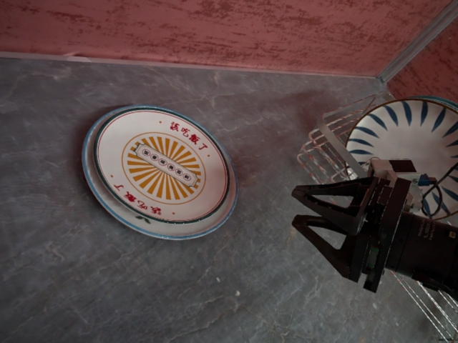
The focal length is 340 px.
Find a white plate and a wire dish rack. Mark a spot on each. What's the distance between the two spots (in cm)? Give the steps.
White plate: pixel (159, 181), depth ~ 42.2 cm
Wire dish rack: pixel (328, 132), depth ~ 50.5 cm
Gap across the image ~ 24.5 cm
Depth gap = 50.5 - 42.2 = 8.3 cm
Total distance = sqrt(gap across the image**2 + depth gap**2) = sqrt(24.5**2 + 8.3**2) = 25.9 cm
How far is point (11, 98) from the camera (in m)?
0.407
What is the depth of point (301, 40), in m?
0.757
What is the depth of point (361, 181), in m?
0.336
